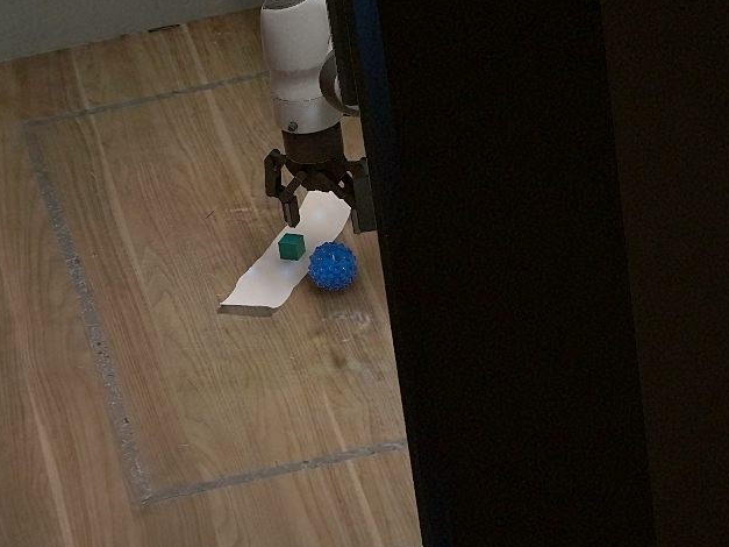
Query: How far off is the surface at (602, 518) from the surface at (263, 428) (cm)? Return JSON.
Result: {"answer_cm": 171}
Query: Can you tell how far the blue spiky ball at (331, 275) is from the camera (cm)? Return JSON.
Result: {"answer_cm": 443}
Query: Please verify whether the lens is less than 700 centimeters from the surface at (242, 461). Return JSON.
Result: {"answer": true}
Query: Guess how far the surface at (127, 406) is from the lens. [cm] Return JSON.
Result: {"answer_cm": 428}
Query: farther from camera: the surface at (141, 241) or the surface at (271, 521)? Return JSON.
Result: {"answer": "surface at (141, 241)"}
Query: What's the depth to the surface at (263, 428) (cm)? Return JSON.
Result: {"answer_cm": 420}
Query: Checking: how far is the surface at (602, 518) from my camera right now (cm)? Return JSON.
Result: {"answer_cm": 251}
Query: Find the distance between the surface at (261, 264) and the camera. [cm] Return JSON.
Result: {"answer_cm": 454}
